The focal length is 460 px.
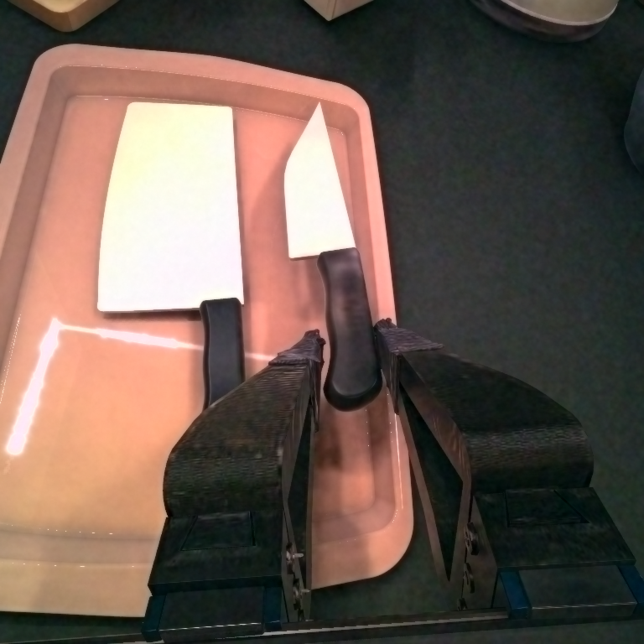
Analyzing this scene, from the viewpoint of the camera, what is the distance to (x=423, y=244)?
0.703 feet

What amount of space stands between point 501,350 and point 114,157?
0.614ft

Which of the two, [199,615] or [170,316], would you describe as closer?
[199,615]

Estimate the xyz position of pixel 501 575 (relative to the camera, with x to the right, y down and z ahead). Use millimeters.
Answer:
(25, 36, 64)

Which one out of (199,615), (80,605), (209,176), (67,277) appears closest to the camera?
(199,615)

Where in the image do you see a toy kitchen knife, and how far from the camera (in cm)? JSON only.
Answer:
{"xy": [316, 238], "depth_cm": 16.3}

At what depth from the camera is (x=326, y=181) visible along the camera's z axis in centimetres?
17.7

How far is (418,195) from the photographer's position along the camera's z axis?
0.226m

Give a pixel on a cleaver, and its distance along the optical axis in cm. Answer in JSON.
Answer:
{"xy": [184, 163], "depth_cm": 19.6}

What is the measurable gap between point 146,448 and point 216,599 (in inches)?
3.94

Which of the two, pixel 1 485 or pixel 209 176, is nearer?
pixel 1 485

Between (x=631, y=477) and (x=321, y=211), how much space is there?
0.167m

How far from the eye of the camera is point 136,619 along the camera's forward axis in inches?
5.39

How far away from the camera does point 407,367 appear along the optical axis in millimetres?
112

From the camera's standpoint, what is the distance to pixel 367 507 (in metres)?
0.160

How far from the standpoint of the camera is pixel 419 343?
124 mm

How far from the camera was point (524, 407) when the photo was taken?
0.081m

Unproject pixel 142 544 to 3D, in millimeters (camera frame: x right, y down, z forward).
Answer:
(-55, 68, 140)

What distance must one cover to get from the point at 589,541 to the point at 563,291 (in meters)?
0.179
